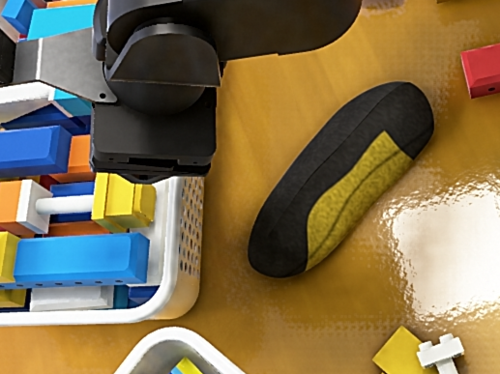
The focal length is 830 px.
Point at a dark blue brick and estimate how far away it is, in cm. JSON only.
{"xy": [4, 162], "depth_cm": 64.3}
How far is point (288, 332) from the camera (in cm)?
62.6
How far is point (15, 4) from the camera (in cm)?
69.4
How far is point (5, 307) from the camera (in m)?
0.651
